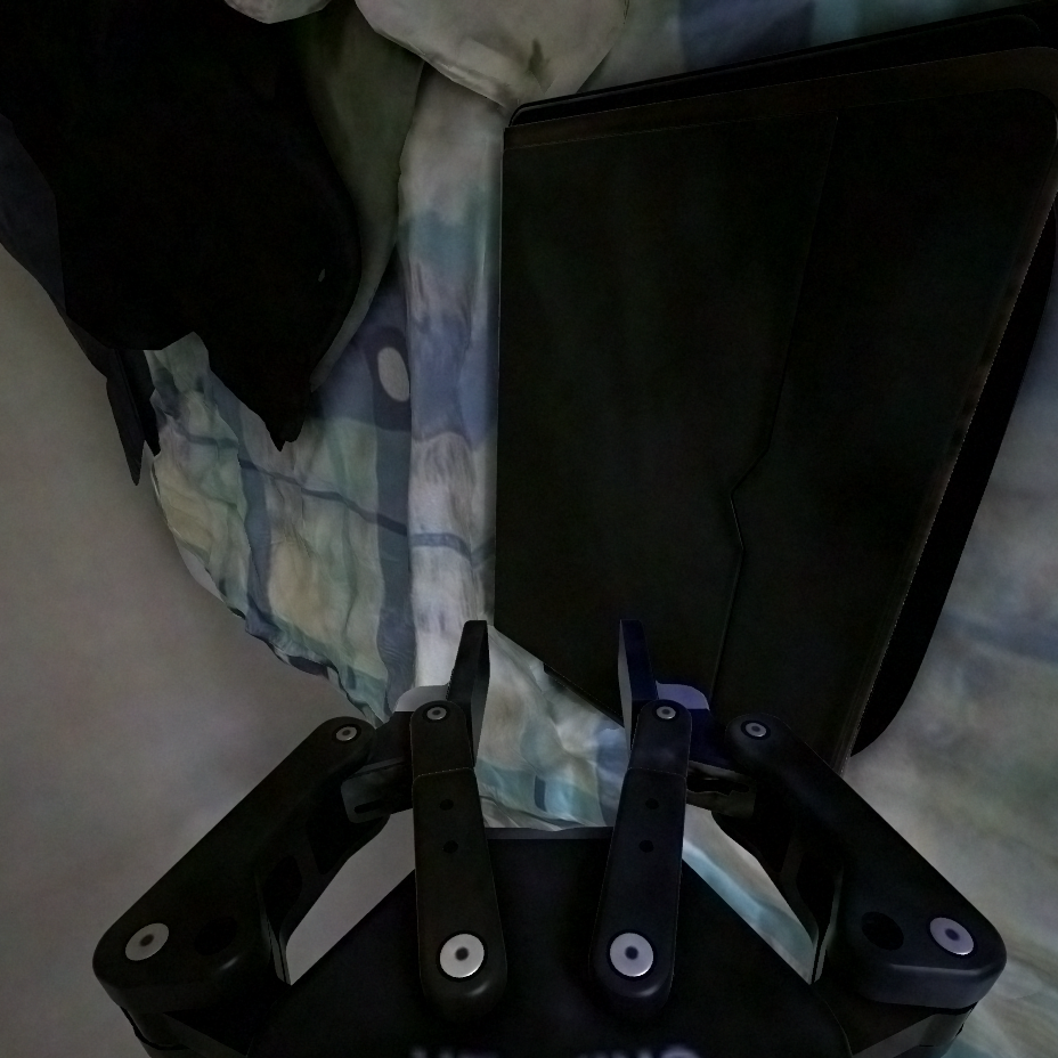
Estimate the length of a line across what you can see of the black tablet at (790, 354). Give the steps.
Physical size ≈ 22.5 cm
Endpoints: (499, 295), (1016, 400)
Size in the image = √((1016 − 499)² + (400 − 295)²) = 528 px
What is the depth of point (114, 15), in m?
0.324
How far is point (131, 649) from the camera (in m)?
1.119
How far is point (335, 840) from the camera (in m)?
0.133
